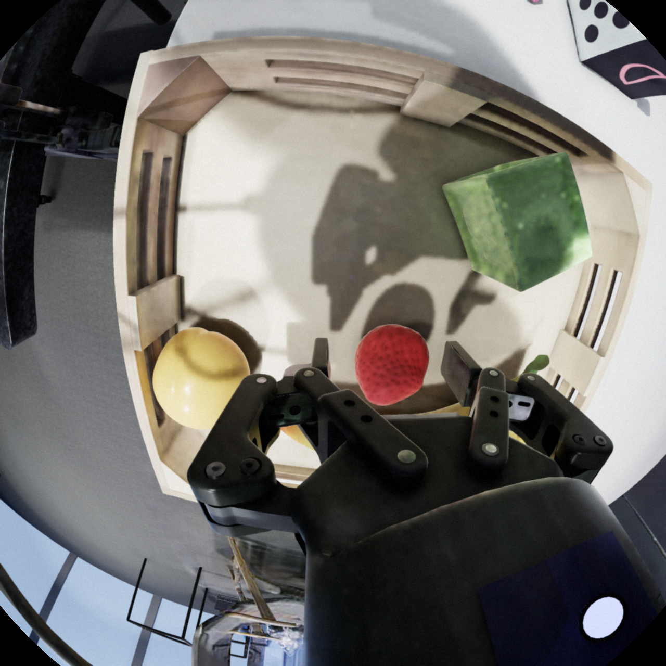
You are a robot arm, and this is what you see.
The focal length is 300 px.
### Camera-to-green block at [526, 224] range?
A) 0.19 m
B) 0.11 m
B

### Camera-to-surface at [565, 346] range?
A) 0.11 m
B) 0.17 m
B

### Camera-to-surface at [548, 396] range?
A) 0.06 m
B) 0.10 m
B

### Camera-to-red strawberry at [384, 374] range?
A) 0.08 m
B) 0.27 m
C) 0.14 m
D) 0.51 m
C

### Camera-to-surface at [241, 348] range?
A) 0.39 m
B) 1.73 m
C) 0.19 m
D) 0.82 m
C

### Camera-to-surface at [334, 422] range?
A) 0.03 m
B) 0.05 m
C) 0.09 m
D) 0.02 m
C

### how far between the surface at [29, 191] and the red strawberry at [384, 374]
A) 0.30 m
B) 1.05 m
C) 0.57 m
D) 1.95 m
A

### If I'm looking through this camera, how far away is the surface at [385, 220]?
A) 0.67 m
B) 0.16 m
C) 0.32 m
B

